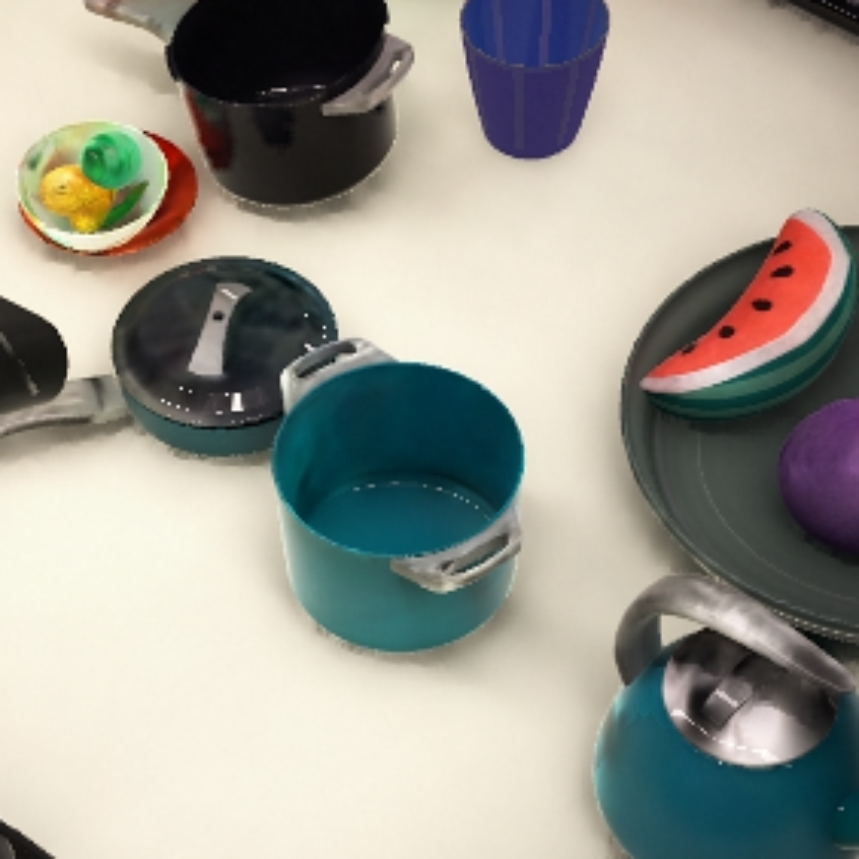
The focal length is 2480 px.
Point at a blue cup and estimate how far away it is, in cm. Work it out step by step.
Location: (531, 35)
Endpoints: (466, 70), (599, 70)
Size in pixels = 599 - 466 = 133 px
Real size ≈ 6.9 cm
Distance from the camera = focal length * real size / size in pixels = 2480 * 6.9 / 133 = 128.7 cm
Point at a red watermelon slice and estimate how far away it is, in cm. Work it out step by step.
Location: (696, 388)
Endpoints: (692, 420), (849, 246)
Size in pixels = sqrt((849 - 692)^2 + (420 - 246)^2) = 234 px
Real size ≈ 11.5 cm
Distance from the camera = focal length * real size / size in pixels = 2480 * 11.5 / 234 = 121.9 cm
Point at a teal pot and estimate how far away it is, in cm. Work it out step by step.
Location: (421, 494)
Endpoints: (397, 359), (397, 651)
Size in pixels = 651 - 359 = 292 px
Real size ≈ 13.4 cm
Distance from the camera = focal length * real size / size in pixels = 2480 * 13.4 / 292 = 113.8 cm
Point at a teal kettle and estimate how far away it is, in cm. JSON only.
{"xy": [787, 808], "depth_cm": 100.2}
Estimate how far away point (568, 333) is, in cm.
125.6
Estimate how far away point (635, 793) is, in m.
1.030
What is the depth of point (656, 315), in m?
1.207
